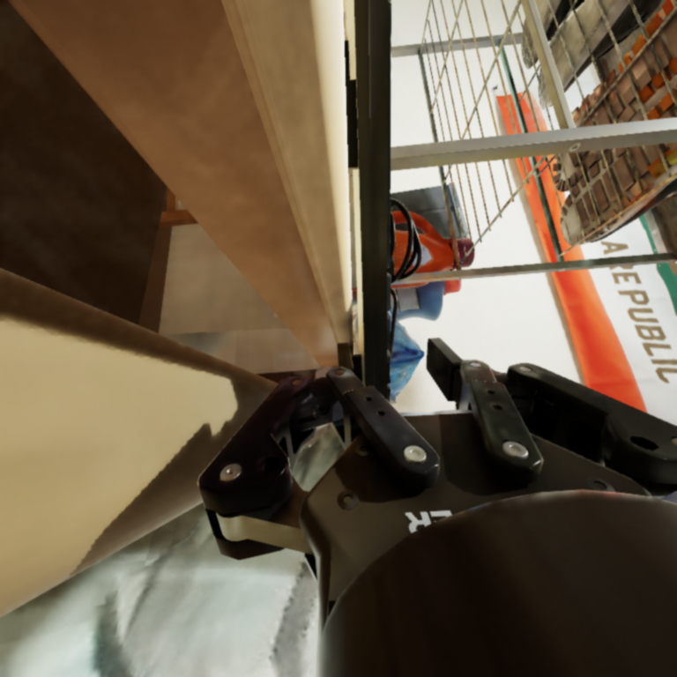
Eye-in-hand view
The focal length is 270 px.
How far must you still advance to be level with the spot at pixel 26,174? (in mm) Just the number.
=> 151
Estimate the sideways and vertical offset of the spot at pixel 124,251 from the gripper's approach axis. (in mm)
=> left by 320; up by 50
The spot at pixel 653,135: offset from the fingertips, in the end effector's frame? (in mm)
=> right by 264; up by 157; forward by 136
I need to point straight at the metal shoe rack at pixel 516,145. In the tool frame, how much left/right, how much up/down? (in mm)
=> right by 139; up by 148
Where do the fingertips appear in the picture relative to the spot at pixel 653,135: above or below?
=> Below
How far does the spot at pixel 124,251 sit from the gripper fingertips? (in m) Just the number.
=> 0.404
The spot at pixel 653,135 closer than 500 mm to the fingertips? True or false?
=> True
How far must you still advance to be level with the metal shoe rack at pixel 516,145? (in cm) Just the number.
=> 13.9
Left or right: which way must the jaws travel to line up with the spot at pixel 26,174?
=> left
